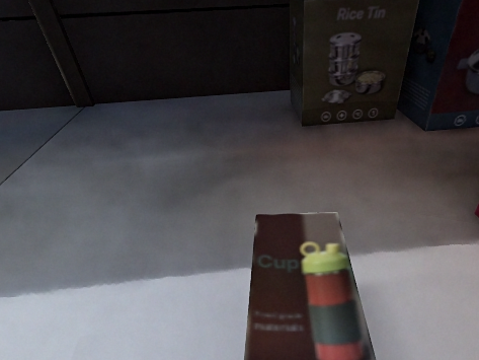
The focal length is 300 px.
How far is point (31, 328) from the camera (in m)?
0.21
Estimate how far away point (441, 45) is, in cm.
38.7
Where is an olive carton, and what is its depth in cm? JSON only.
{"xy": [344, 33], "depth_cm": 39.8}
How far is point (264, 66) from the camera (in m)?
0.59
